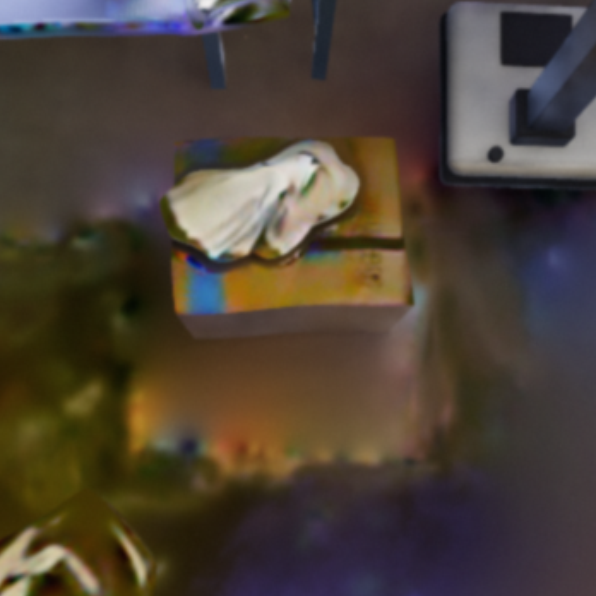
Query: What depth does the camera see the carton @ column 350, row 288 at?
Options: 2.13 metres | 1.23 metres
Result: 2.13 metres
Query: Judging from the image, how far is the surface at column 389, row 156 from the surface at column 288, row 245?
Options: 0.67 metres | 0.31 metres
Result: 0.31 metres
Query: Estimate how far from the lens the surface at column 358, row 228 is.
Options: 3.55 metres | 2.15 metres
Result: 2.15 metres
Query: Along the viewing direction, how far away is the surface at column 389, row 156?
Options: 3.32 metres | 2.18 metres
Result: 2.18 metres
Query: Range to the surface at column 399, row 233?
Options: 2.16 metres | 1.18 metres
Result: 2.16 metres
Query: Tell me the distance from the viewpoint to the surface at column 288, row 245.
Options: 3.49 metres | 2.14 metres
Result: 2.14 metres
